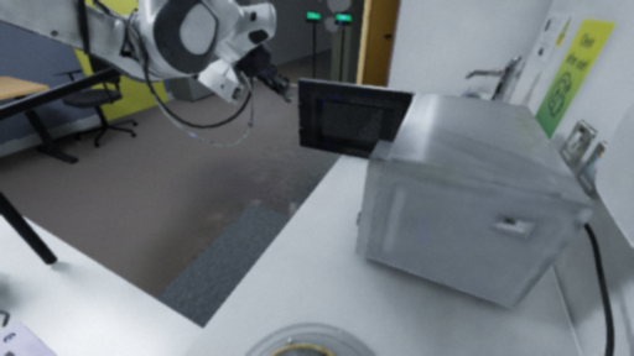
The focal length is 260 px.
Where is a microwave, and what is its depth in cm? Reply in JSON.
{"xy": [466, 181], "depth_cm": 37.5}
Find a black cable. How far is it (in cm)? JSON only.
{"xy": [607, 312], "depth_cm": 34.5}
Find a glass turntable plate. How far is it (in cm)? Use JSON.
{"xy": [341, 343], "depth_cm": 41.7}
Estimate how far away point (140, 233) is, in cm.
182.6
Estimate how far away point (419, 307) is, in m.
0.478
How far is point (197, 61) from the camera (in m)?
0.372
